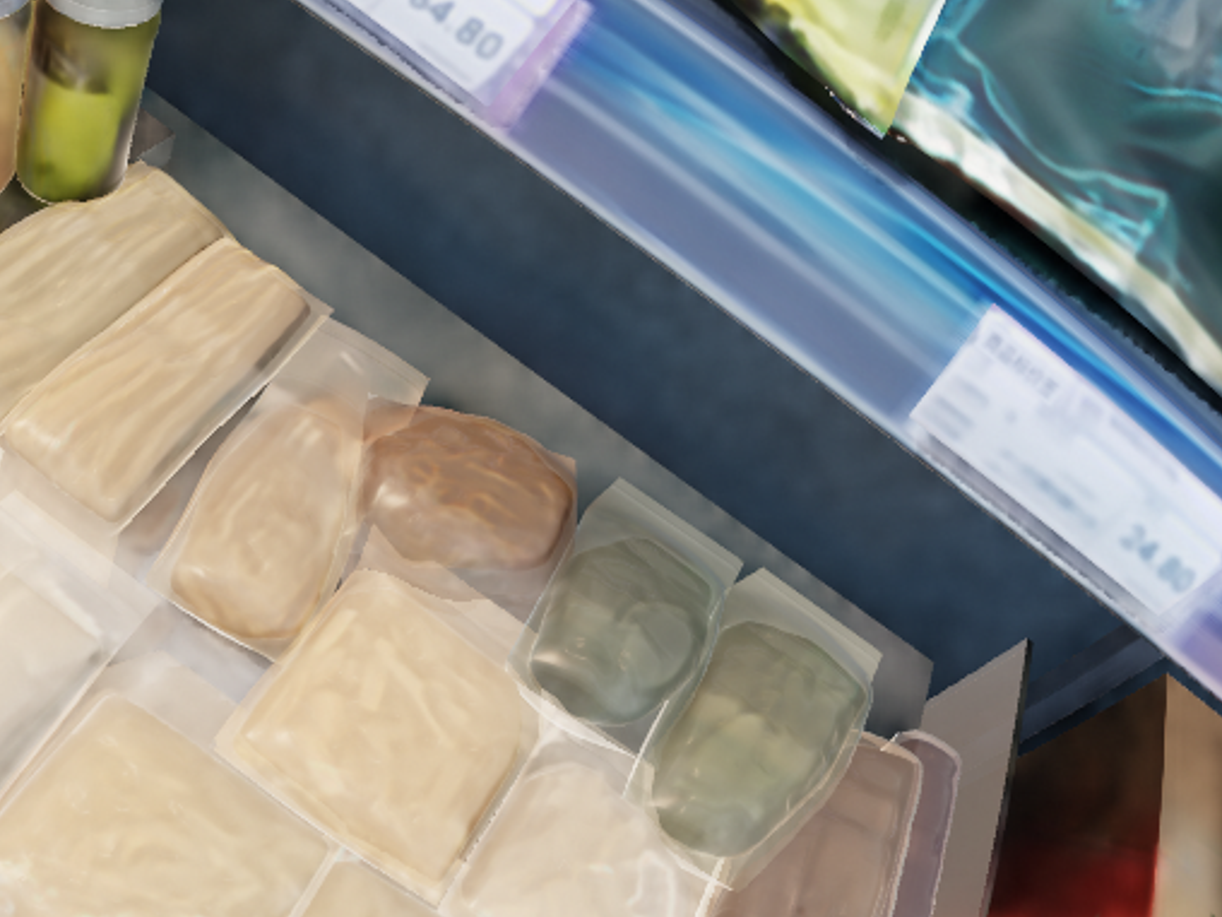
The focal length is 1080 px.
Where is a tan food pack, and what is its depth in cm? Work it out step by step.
Position in the image: (446, 732)
Endpoints: (298, 643), (514, 780)
Size in the image = sqrt((514 - 298)^2 + (780 - 643)^2) = 256 px
True size: about 10.9 cm
Depth = focal length * true size / size in the image = 1080 * 10.9 / 256 = 46.0 cm
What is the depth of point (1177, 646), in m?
0.237
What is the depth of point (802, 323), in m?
0.240
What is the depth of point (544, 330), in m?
0.630
